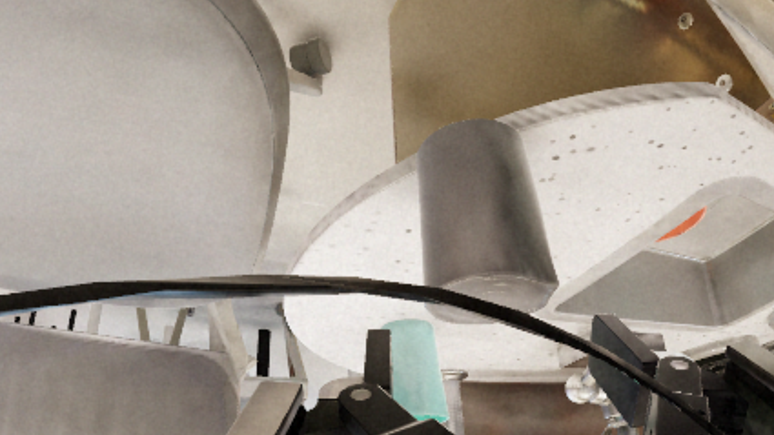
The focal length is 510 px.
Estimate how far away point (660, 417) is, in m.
0.089
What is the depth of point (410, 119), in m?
0.586
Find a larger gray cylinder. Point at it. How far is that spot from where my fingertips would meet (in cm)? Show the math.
Where the fingertips would meet: pixel (490, 336), depth: about 16.7 cm
Larger gray cylinder: pixel (492, 244), depth: about 15.1 cm
Ahead = object depth - fingertip depth = 15.1 - 16.7 = -1.6 cm
Right of the fingertips: about -0.3 cm
Down from the fingertips: about -3.0 cm
Distance = sqrt(ahead^2 + right^2 + down^2) = sqrt((-1.6)^2 + (-0.3)^2 + (-3.0)^2) = 3.4 cm
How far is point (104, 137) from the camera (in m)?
0.288
